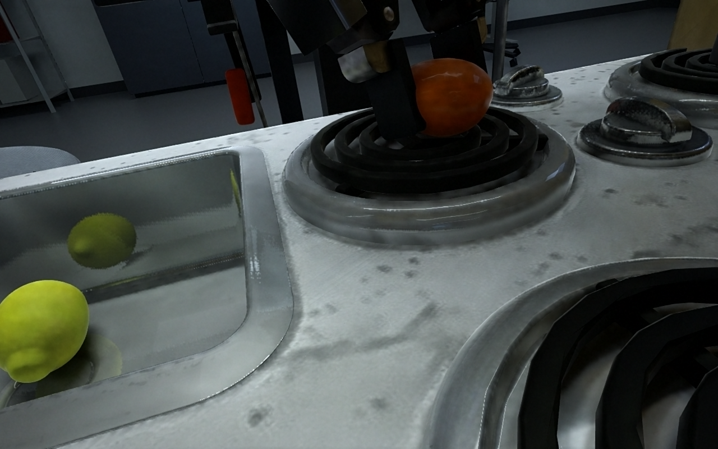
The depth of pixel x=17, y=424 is 9 centimeters.
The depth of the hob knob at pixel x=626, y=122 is 18 centimeters.
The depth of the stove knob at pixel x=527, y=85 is 25 centimeters.
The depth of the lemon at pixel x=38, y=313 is 18 centimeters.
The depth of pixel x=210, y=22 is 30 centimeters.
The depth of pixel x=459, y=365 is 8 centimeters.
